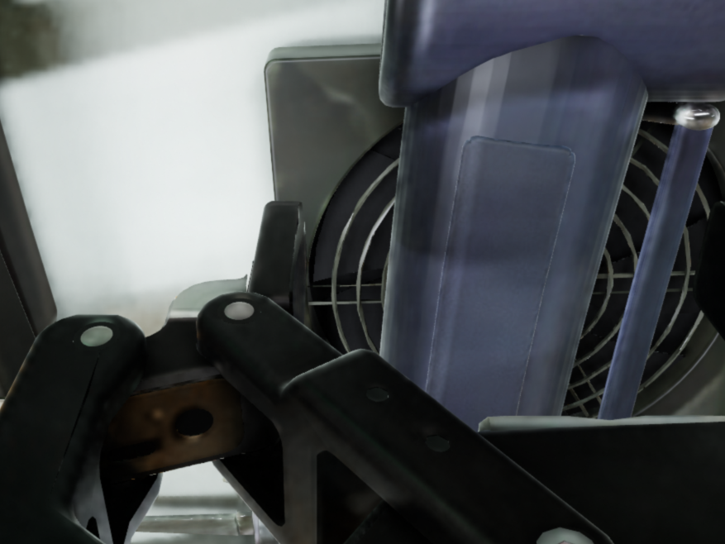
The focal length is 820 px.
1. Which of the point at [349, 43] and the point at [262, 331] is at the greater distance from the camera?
point at [349, 43]
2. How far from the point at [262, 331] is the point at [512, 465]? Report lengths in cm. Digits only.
4.1
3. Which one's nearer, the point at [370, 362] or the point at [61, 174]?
point at [370, 362]
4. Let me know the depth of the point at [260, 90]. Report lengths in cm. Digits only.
20.0
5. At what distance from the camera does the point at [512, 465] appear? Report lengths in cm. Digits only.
8.1
